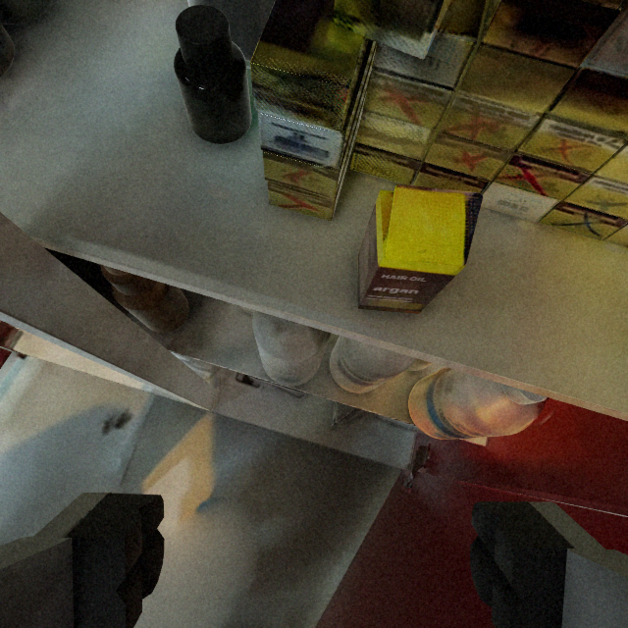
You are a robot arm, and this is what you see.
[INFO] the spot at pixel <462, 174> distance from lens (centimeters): 28.6
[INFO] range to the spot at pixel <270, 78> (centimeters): 19.7
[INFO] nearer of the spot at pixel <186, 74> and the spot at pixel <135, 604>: spot at pixel <135, 604>
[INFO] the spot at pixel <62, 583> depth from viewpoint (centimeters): 6.6
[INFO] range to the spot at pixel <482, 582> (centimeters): 7.9
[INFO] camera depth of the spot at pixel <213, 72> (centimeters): 26.1
